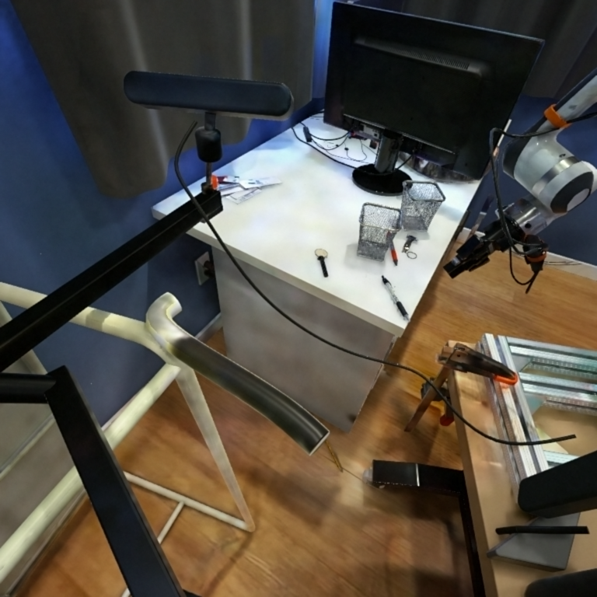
what depth is the grey angular slab @ (x=515, y=549) at
42.1 cm from the camera.
Need depth of the small mesh bin @ (x=375, y=255) from the camera.
87.0 cm from the camera.
Do you think the black monitor @ (x=389, y=82) or pixel (x=36, y=431) is closer to the camera?
Going with pixel (x=36, y=431).
Pixel (x=563, y=246) or pixel (x=108, y=348), which one's closer?
That would be pixel (x=108, y=348).
